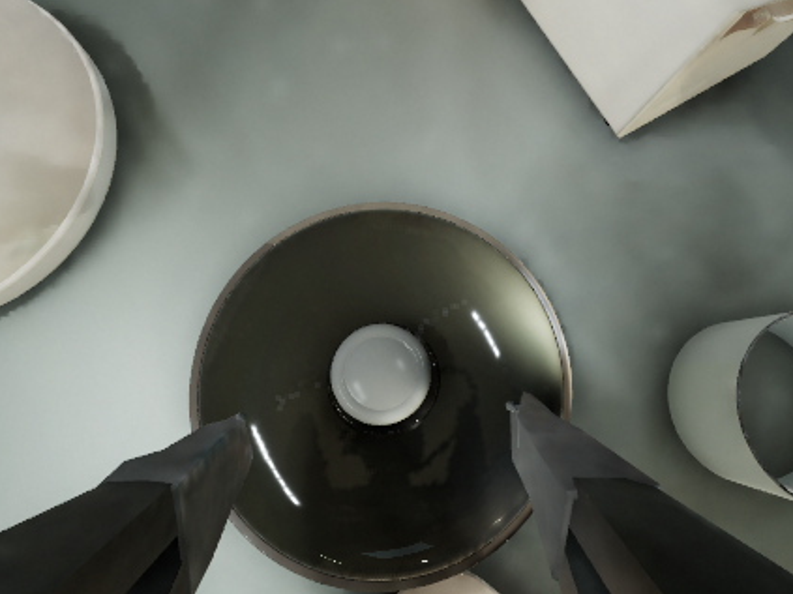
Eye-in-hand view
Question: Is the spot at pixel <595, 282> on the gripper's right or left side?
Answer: right

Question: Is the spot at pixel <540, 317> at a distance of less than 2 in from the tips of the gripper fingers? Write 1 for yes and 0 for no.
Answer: 0

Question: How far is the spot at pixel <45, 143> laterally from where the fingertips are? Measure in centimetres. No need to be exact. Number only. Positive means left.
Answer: 10

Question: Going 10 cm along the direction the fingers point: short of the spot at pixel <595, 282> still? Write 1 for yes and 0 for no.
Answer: 0

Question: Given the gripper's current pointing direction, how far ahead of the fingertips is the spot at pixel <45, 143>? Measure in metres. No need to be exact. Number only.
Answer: 0.06

